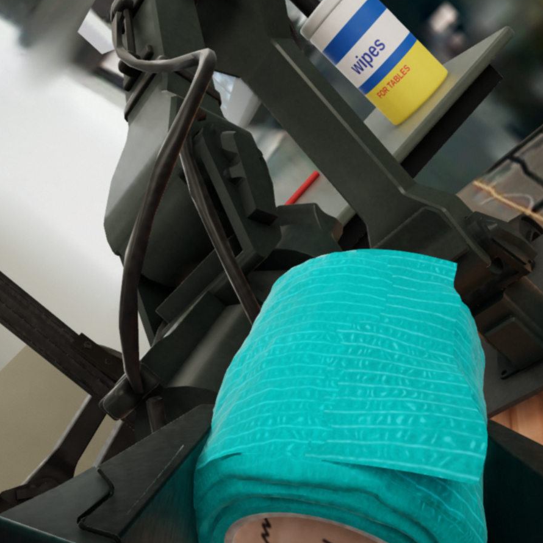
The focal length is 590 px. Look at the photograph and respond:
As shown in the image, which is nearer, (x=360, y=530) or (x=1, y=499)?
(x=360, y=530)

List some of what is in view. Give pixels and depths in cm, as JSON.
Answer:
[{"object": "wipes canister", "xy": [365, 35], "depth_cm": 90.8}]

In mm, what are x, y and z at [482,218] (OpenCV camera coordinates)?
(147, -37, 414)

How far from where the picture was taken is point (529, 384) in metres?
0.433

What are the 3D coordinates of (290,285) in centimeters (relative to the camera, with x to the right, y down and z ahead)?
(0.3, 0.2, 10.6)

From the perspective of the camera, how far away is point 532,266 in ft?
1.786

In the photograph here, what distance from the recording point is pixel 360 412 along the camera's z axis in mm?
76

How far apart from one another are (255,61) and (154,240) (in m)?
0.233

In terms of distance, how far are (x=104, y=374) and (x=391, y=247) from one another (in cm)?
33.2

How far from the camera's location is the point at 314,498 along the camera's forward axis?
0.072 metres

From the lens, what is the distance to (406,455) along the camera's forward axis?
7.0cm

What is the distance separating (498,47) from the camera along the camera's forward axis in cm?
84.3

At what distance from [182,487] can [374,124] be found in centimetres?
122.1

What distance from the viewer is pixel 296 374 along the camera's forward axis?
0.085 metres

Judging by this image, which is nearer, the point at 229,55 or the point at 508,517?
the point at 508,517

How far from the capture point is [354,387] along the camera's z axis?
0.080 metres

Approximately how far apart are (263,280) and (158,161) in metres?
0.104

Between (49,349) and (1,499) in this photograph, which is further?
(1,499)
